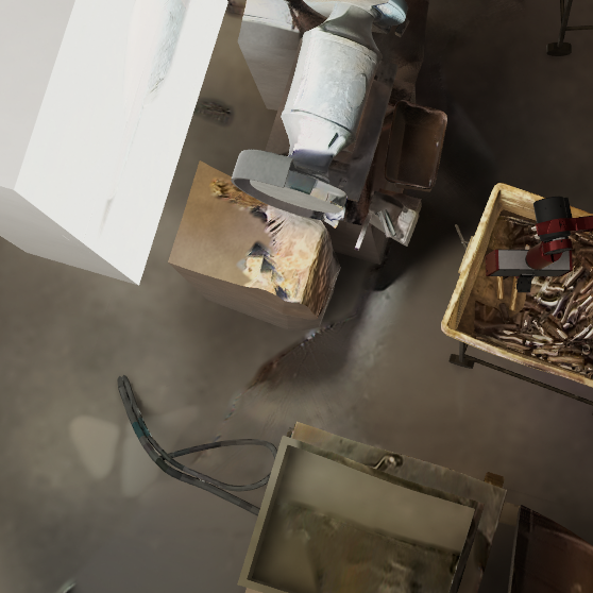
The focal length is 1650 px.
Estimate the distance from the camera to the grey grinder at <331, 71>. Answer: That's 3.33 meters.
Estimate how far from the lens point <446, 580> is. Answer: Point <446, 580> sits about 3.52 meters away.
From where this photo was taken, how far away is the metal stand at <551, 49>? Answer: 4.27 meters from the camera.
